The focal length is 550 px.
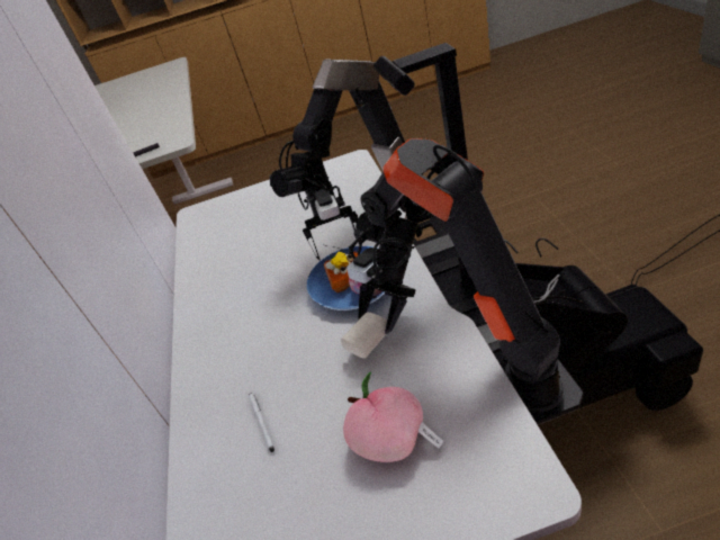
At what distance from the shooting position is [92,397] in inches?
30.42

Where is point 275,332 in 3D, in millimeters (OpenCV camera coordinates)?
(-177, 130, 1136)

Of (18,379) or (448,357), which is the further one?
(448,357)

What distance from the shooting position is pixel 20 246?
72.2 cm

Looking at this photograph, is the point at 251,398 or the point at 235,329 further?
the point at 235,329

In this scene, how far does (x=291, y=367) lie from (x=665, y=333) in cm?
103.4

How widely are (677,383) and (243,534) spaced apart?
1260 millimetres

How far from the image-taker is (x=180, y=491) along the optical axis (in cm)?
90.0

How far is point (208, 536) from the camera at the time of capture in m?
0.83

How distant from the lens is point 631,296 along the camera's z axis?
157.6cm

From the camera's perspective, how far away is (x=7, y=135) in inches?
31.05

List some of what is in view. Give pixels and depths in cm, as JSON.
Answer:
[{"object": "pink plush peach", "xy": [376, 432], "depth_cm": 81.8}, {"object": "white block", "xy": [358, 334], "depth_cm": 99.6}]

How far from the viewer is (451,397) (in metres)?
0.92

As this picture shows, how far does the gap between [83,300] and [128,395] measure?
171mm

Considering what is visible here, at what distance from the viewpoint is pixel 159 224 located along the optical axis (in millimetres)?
1422

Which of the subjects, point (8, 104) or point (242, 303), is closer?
point (8, 104)

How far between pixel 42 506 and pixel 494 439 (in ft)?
1.99

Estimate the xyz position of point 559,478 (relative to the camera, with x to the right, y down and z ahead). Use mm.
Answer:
(284, 297, 776)
